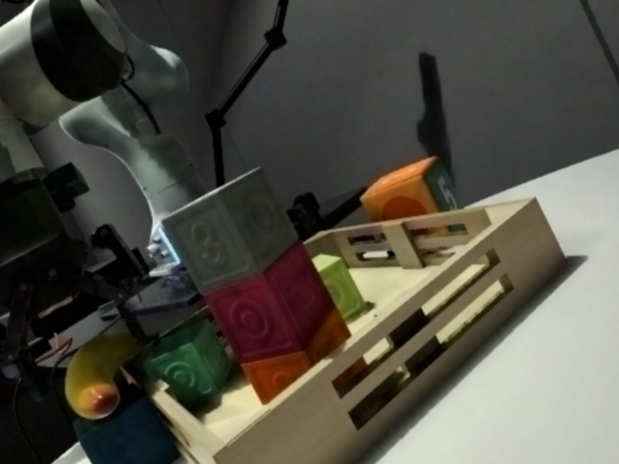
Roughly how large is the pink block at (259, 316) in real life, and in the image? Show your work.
Real span ~ 7.3 cm
Edges: (224, 336), (324, 282)
Span in the image = sqrt((324 - 224)**2 + (336 - 282)**2) = 114 px
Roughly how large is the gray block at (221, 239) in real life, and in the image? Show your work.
Real span ~ 7.4 cm
Edges: (182, 260), (283, 207)
Span in the image = sqrt((283 - 182)**2 + (260 - 207)**2) = 114 px
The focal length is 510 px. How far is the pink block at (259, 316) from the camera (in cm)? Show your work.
Distance = focal length * real span / span in the image = 510 * 7.3 / 114 = 32.7 cm
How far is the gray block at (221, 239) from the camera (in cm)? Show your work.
Distance = focal length * real span / span in the image = 510 * 7.4 / 114 = 33.1 cm
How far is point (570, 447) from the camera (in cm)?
21.5
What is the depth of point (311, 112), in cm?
185.1
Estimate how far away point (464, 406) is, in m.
0.27
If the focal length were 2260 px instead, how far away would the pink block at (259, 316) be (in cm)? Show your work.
Distance = focal length * real span / span in the image = 2260 * 7.3 / 114 = 144.7 cm
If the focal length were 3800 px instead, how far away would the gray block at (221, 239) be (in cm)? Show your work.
Distance = focal length * real span / span in the image = 3800 * 7.4 / 114 = 246.7 cm
